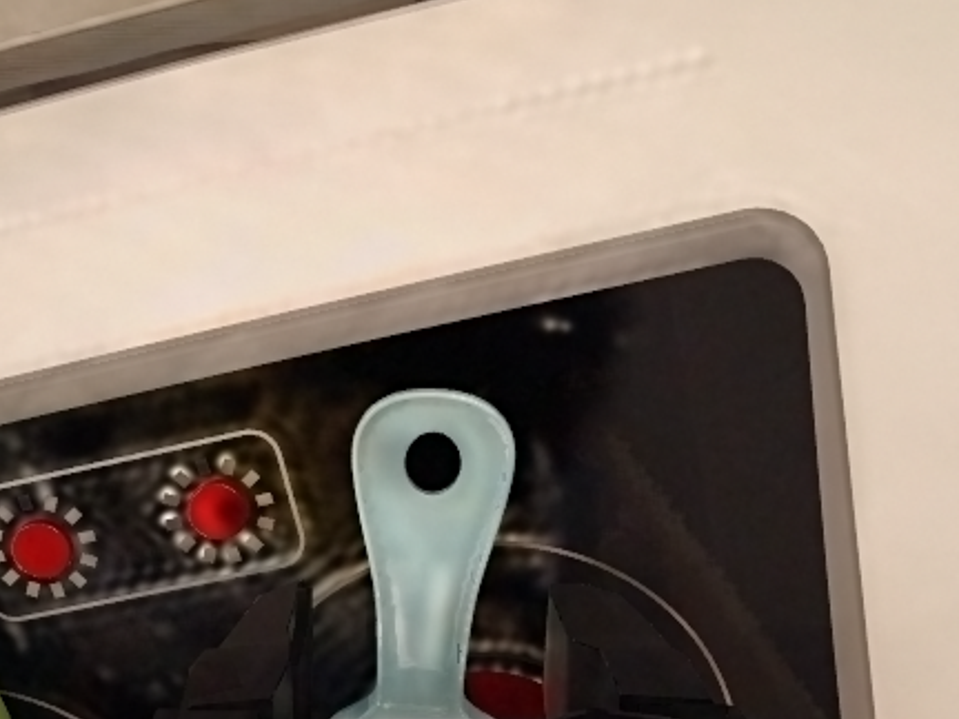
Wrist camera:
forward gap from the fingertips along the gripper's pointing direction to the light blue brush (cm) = 1.2
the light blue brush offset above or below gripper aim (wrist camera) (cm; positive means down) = -1.2
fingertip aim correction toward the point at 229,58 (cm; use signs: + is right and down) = (-3.5, -10.3)
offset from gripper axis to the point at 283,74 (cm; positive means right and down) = (-2.6, -10.0)
